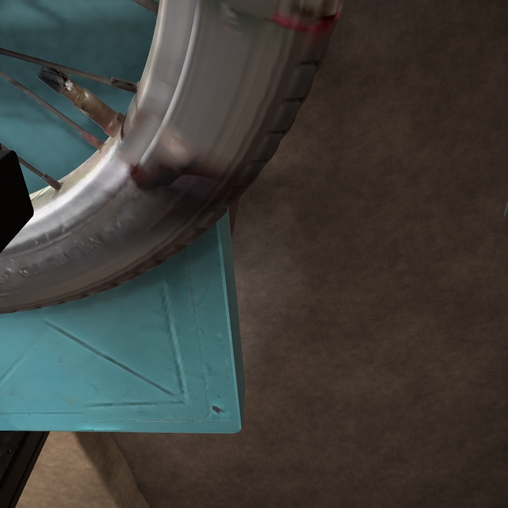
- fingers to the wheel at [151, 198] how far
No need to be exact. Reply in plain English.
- About 12 cm from the wheel at [151, 198].
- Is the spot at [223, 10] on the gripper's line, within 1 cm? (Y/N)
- N.
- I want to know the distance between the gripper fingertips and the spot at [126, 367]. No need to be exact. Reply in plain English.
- I estimate 29 cm.
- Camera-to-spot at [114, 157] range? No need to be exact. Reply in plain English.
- About 19 cm.
